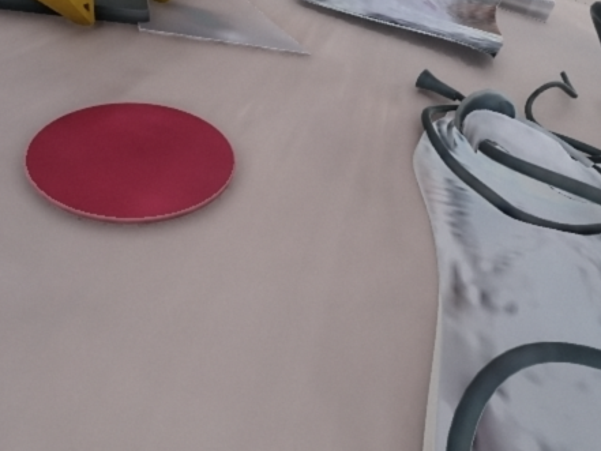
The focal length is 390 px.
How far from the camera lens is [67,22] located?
10.25 inches

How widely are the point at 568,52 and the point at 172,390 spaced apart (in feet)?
1.983

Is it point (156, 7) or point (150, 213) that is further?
point (156, 7)

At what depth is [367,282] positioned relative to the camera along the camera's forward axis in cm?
15.4

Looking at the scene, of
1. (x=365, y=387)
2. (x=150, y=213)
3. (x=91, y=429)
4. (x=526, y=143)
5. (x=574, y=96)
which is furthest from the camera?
(x=574, y=96)

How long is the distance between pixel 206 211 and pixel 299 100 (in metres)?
0.123

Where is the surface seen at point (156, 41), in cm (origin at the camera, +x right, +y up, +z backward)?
(-10.2, 12.9, -26.9)

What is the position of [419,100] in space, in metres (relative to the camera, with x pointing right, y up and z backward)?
(0.088, 0.093, -0.292)

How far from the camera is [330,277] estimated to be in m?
0.152

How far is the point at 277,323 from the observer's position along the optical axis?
132 mm

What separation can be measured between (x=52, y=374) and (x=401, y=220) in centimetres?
14.7

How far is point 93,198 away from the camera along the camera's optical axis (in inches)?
5.84

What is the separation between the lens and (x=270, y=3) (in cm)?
38.9

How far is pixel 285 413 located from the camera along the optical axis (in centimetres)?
11.2

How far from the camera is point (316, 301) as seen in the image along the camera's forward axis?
14.2 centimetres

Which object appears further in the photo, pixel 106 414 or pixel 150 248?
pixel 150 248

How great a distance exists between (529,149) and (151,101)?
204mm
